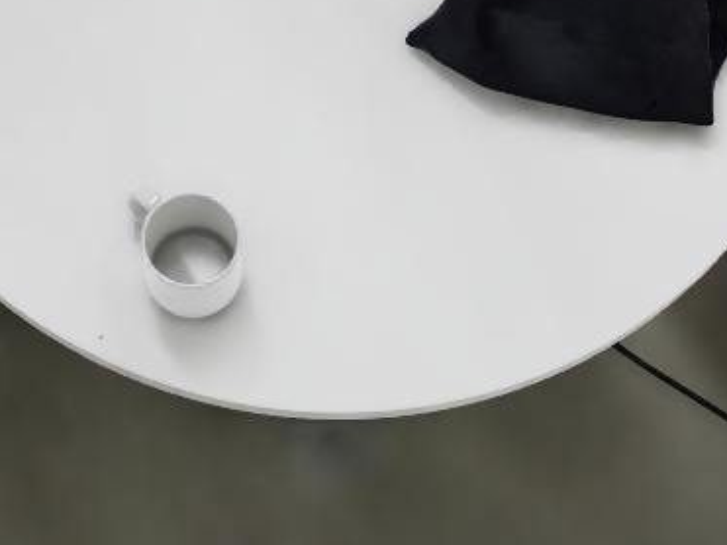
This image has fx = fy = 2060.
Query: Estimate how far from the lens the white mug near 191,247 is. Reply in plain English.
Result: The white mug near 191,247 sits about 5.7 feet away.
Query: Estimate how far from the lens pixel 722,81 is. Reply in plain English.
Result: Pixel 722,81 sits about 6.0 feet away.
Query: Estimate how far from the lens pixel 18,447 is. Reply in plain English.
Result: Pixel 18,447 sits about 8.0 feet away.
